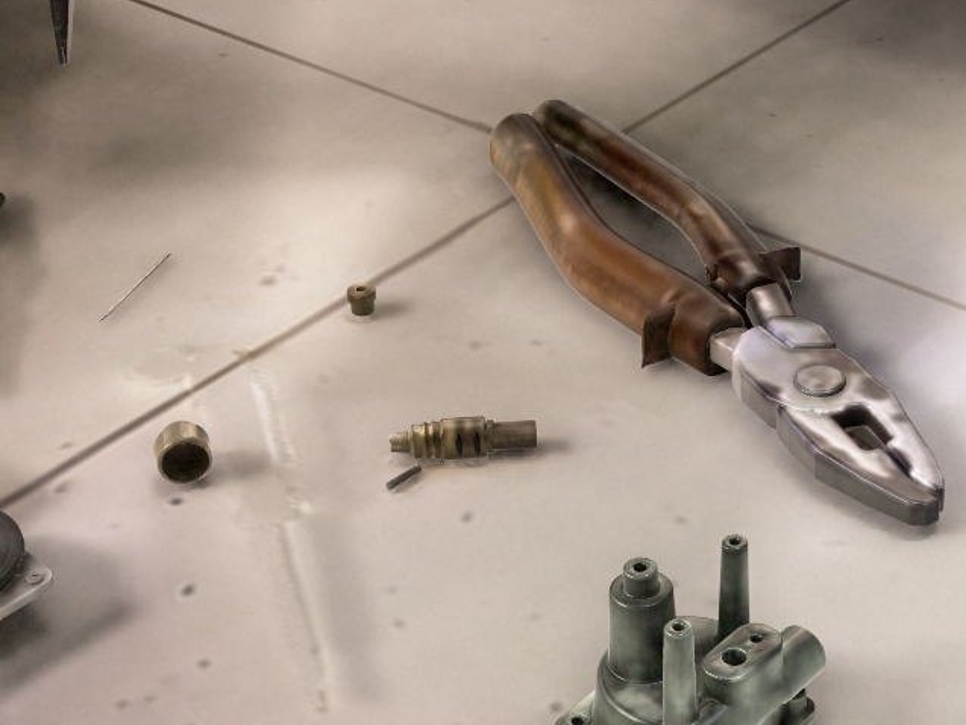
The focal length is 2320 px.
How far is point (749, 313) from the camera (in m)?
0.60
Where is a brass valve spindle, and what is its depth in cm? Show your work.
Location: (445, 439)
Edges: (391, 443), (536, 433)
Span in the image = √((536 - 391)² + (443 - 433)²) = 145 px
Real span ≈ 3.5 cm
Depth = focal length · real span / span in the image = 2320 · 3.5 / 145 = 56.0 cm
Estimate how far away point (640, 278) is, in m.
0.60
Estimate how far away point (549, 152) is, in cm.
65.4
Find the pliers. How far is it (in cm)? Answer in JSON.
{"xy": [887, 463], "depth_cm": 53.4}
